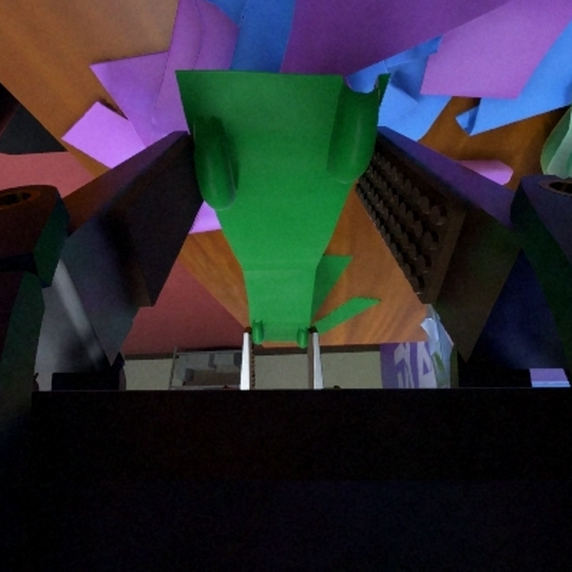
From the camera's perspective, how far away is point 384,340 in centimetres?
81.2

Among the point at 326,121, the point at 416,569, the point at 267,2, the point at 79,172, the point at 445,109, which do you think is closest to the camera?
the point at 416,569

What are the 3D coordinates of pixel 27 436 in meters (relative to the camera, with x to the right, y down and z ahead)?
(-0.015, 0.008, 0.018)

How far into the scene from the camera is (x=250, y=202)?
113mm

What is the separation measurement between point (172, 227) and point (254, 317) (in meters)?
0.200

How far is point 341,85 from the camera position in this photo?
0.069m

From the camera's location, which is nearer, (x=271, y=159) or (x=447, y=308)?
(x=447, y=308)

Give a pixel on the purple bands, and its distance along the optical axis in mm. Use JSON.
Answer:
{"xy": [134, 98], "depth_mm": 166}

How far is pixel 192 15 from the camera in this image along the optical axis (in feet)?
0.419

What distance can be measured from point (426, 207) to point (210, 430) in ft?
0.159

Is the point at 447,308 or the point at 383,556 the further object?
the point at 447,308

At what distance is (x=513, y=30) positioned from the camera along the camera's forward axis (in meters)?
0.128

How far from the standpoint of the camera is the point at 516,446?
20 mm

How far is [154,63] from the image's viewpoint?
14.8cm

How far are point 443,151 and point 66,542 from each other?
0.269 meters

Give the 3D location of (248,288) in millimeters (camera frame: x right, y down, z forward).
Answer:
(-29, -5, 226)

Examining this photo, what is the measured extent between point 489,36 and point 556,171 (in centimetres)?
10.4

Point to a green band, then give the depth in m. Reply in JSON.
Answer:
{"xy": [317, 149], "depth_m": 0.089}

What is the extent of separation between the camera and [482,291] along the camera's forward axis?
0.045 metres
